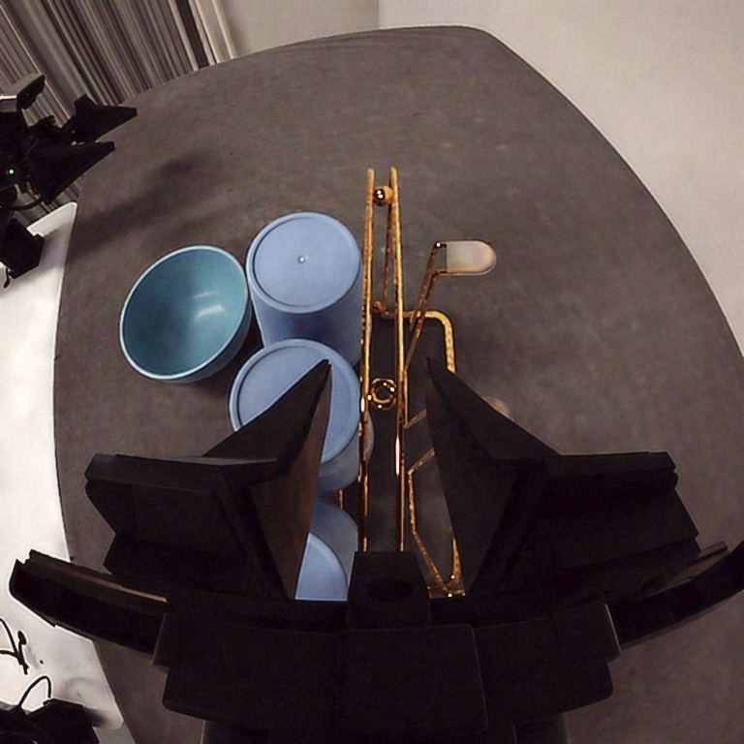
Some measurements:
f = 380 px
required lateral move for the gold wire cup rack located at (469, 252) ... right
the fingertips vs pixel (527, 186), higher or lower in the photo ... lower
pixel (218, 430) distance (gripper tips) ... 22 cm
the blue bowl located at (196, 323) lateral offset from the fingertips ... 17 cm left
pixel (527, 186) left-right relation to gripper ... right
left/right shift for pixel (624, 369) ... 24 cm right
